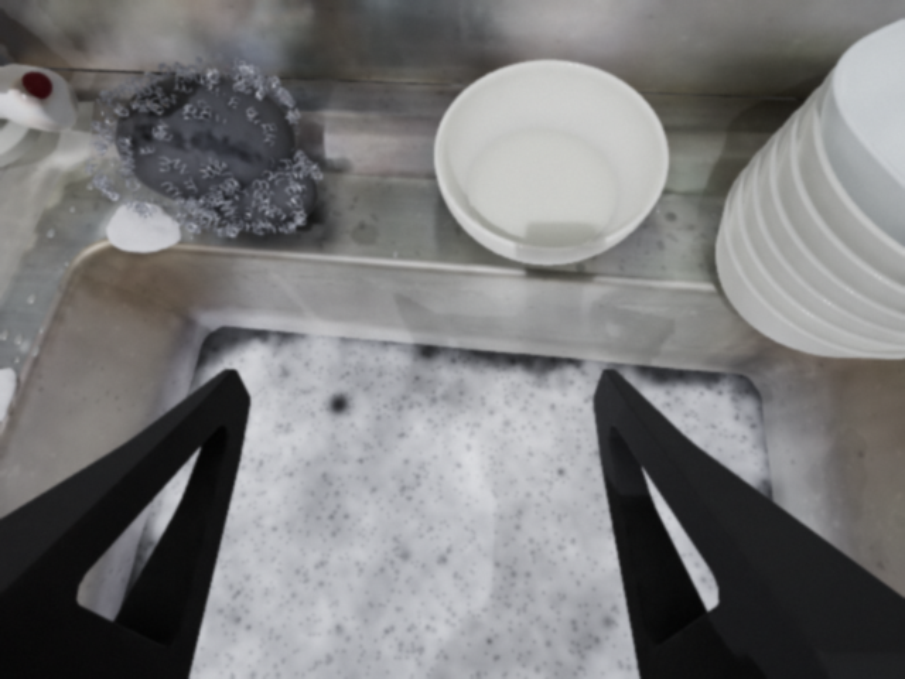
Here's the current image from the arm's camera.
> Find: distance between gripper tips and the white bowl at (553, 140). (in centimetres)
Approx. 14.7 cm.
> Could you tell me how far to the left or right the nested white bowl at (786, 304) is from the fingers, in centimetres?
Right: 12.2 cm.
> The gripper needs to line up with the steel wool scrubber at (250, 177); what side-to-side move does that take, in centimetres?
Left: 7.9 cm.
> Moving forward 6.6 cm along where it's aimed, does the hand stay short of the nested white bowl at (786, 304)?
No.
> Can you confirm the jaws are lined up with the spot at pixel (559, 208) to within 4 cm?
No.
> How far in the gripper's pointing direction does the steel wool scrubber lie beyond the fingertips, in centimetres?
Approx. 10.9 cm.
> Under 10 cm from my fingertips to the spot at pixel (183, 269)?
No.
